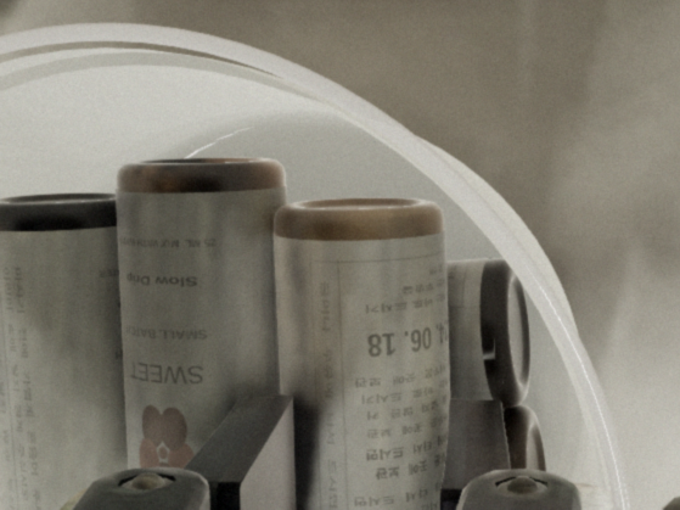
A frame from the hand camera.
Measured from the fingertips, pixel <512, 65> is 0.071 m away.
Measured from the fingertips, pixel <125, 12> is 0.097 m away.
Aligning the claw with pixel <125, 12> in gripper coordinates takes 0.048 m left and 0.066 m up.
